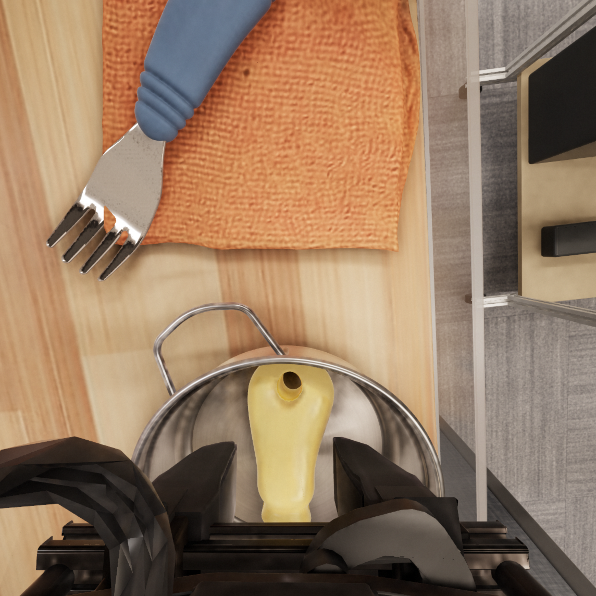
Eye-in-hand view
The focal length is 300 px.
Checking: how far is the toy knife near (285,488) from my camera right now? A rough figure will do.
10 cm
What distance separates the fork near (166,99) from the camera? A rough figure will do.
9 cm
Depth reading at the surface at (232,354)? A rough figure will do.
12 cm
